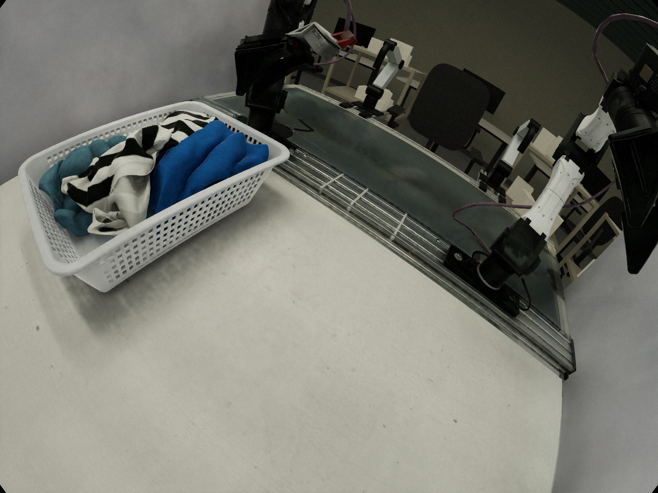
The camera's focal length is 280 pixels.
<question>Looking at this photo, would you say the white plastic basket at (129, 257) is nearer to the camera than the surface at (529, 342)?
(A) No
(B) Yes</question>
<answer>B</answer>
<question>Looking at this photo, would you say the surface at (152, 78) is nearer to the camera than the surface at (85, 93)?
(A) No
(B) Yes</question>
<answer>A</answer>
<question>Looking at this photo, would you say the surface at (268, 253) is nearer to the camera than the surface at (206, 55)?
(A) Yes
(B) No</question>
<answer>A</answer>
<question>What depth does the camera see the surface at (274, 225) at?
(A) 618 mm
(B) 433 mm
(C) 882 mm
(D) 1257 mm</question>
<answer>B</answer>
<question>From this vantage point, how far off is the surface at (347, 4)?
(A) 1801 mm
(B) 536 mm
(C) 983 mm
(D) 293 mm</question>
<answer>D</answer>
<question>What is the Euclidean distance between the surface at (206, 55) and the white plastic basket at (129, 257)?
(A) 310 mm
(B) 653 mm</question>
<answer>B</answer>
